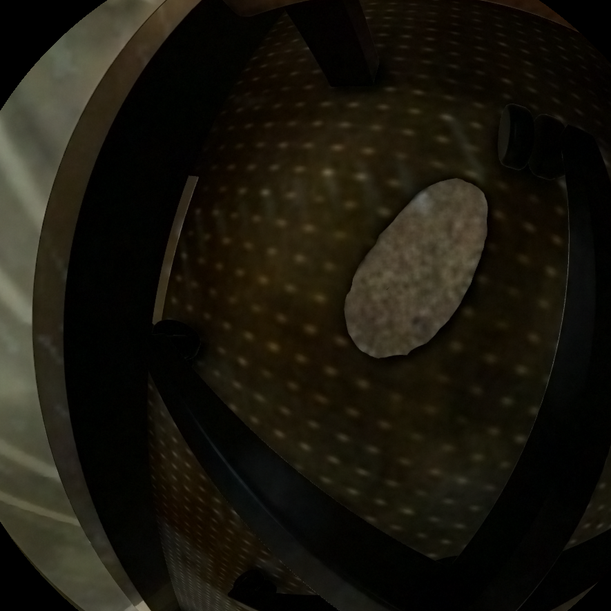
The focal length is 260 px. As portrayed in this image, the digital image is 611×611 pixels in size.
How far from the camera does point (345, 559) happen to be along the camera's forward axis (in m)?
0.081

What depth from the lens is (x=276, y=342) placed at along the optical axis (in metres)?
0.217

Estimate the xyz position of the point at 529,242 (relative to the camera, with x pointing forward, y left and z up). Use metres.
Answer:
(0.137, -0.158, 0.047)

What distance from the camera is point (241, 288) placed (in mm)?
232

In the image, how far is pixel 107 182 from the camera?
0.183m

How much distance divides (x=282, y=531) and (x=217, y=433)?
0.214 feet

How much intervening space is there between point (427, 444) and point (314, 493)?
9.9 cm

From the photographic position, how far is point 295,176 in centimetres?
21.2

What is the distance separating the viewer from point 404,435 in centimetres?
17.3

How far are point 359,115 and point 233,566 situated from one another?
60.4cm

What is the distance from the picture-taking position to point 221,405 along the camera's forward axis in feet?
0.519

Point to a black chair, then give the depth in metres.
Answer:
(572, 450), 0.048 metres

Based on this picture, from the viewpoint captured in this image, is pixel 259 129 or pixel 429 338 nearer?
pixel 429 338

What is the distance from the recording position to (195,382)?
166 millimetres

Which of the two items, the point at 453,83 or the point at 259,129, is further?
the point at 259,129

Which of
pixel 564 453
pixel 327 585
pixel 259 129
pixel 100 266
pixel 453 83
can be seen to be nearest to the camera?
pixel 564 453

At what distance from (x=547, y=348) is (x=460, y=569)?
0.156 m

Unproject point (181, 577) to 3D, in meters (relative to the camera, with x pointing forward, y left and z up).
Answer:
(0.344, 0.323, -0.655)
